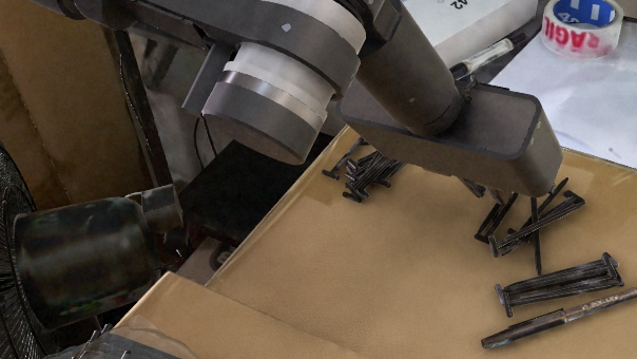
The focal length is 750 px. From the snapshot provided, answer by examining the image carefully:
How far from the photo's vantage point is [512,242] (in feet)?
1.978

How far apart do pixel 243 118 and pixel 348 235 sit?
0.302 meters

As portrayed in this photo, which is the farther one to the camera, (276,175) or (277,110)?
(276,175)

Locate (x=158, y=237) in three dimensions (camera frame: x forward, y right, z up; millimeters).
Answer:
(1753, -367, -132)

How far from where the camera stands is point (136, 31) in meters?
1.113

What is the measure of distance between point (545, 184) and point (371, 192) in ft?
0.639

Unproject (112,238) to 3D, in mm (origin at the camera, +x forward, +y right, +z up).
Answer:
(856, -231, -66)

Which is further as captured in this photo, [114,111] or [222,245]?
[114,111]

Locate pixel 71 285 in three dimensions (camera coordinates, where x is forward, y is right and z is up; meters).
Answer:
(0.849, -0.274, -0.118)

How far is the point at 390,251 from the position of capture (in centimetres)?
61.5

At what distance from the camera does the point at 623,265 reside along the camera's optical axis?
57.6cm

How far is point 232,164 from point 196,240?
46.4cm

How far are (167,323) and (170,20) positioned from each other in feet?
0.759

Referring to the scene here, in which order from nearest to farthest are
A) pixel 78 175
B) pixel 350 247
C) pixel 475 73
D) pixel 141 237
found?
pixel 350 247 < pixel 141 237 < pixel 475 73 < pixel 78 175

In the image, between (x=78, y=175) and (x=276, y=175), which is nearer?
(x=276, y=175)

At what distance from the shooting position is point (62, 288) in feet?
2.783

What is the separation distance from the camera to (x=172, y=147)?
1.853 metres

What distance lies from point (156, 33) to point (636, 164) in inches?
26.49

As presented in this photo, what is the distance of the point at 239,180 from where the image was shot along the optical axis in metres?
1.427

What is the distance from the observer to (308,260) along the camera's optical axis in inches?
24.39

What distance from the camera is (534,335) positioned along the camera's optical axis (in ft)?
1.777

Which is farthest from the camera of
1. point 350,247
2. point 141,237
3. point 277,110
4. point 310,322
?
point 141,237

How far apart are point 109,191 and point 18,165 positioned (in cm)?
20.0
